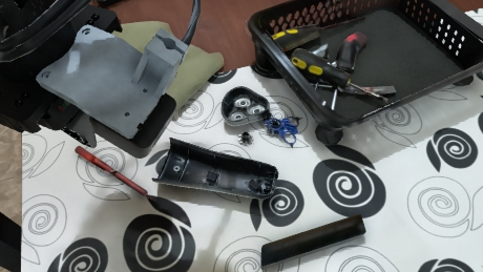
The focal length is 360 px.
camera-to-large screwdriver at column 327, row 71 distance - 42.3 cm
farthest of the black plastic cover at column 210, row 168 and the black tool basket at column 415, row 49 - The black tool basket
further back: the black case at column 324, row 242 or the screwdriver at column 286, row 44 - The screwdriver
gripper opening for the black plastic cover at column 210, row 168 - 4.2 cm
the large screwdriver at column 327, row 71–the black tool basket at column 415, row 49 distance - 13.8 cm
